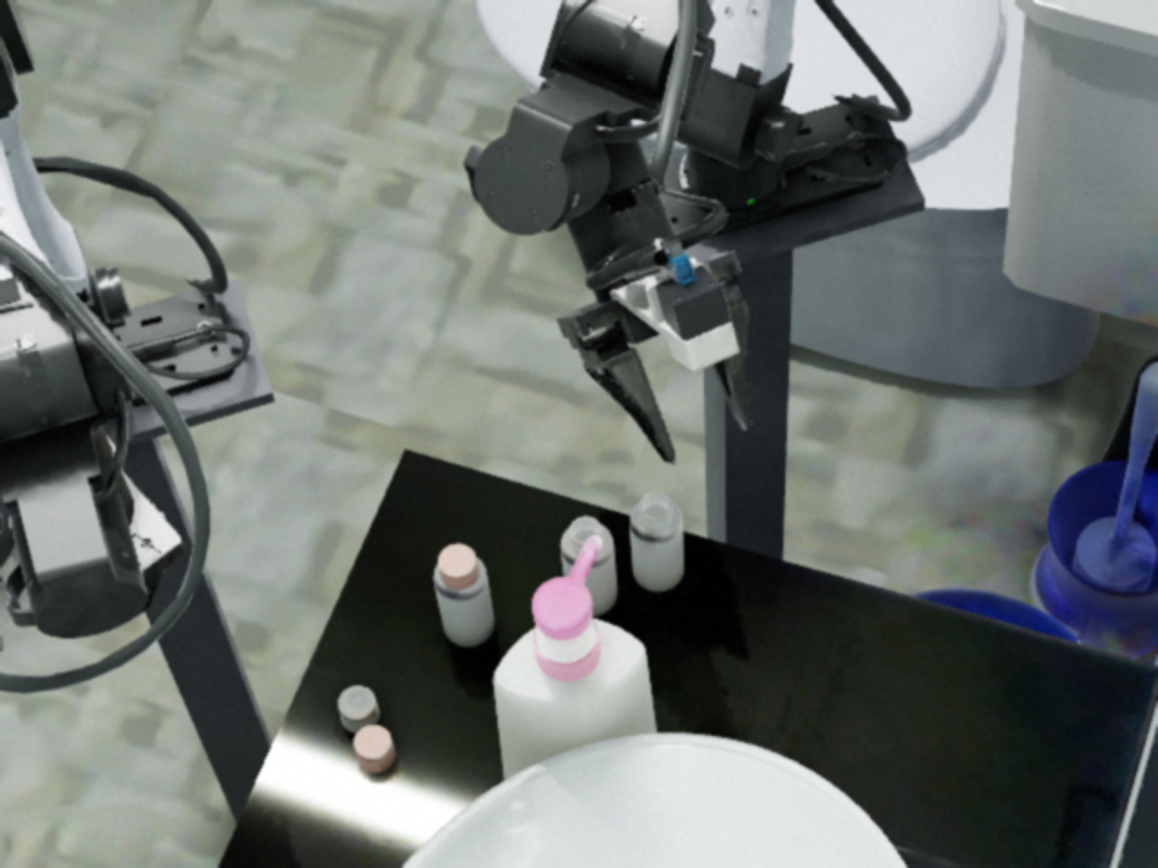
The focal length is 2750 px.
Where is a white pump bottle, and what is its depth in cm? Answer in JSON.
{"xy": [597, 677], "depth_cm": 150.1}
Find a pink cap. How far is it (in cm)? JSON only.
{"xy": [455, 577], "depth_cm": 164.8}
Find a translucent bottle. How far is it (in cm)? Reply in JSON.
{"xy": [460, 619], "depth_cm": 168.7}
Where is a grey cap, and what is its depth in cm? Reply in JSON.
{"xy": [362, 713], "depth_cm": 168.4}
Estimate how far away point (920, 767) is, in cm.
167.0
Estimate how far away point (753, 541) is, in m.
2.28
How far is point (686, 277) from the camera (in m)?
1.50
